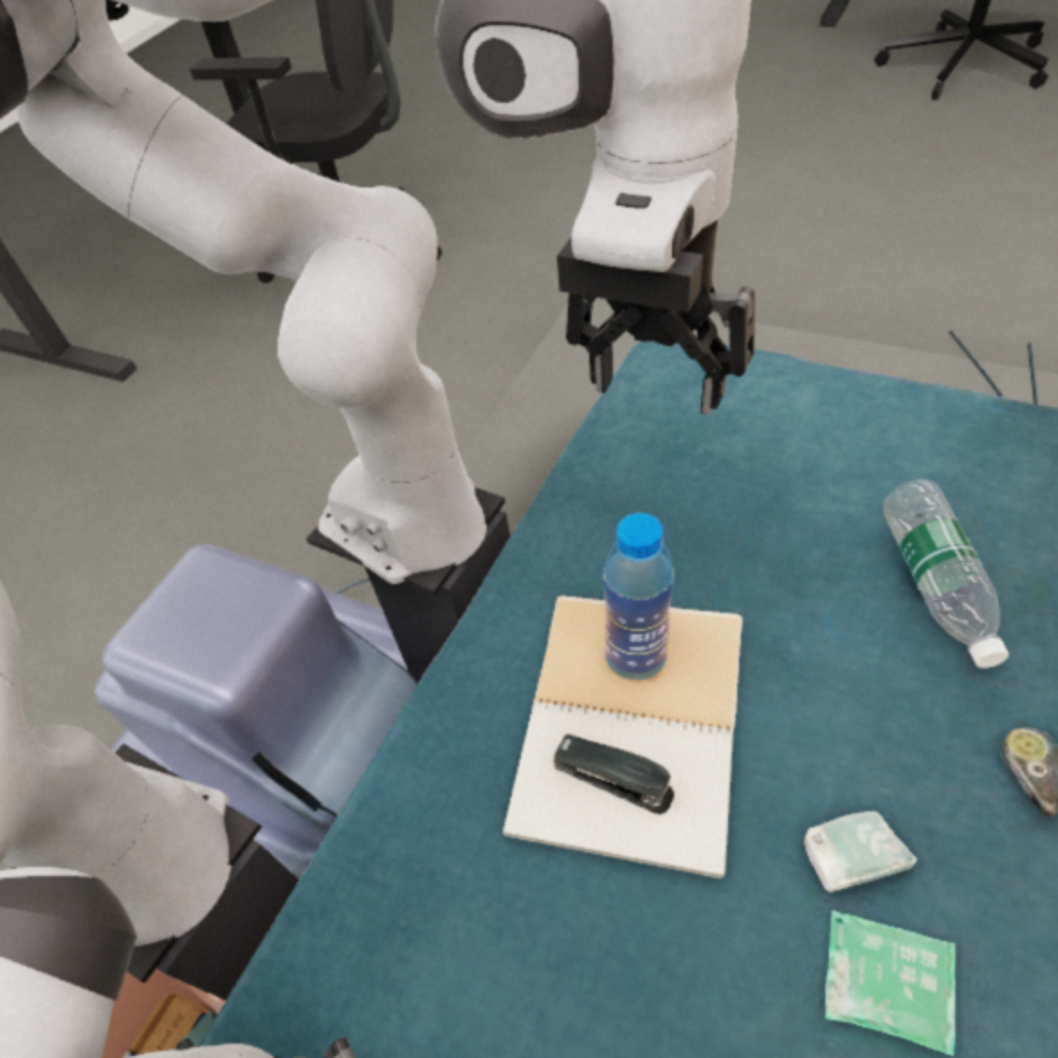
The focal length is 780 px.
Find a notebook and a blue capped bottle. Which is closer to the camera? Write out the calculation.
Notebook: at (689, 685), depth ≈ 84.2 cm
Blue capped bottle: at (629, 619), depth ≈ 75.6 cm
Comparison: 75.6 < 84.2
Closer to the camera: blue capped bottle
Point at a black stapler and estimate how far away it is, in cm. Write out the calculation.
Position in the image: (620, 768)
Endpoints: (559, 744), (673, 796)
Apparent span = sqrt((673 - 559)^2 + (796 - 744)^2) = 125 px
Real span ≈ 12.2 cm
Depth = focal length * real span / apparent span = 780 * 12.2 / 125 = 76.1 cm
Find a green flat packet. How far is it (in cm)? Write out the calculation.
Position in the image: (903, 1003)
Endpoints: (879, 1030), (907, 930)
Apparent span = sqrt((907 - 879)^2 + (1030 - 930)^2) = 104 px
Real span ≈ 8.9 cm
Depth = focal length * real span / apparent span = 780 * 8.9 / 104 = 66.8 cm
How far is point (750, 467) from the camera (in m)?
1.022
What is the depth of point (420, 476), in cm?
86.7
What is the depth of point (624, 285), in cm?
50.7
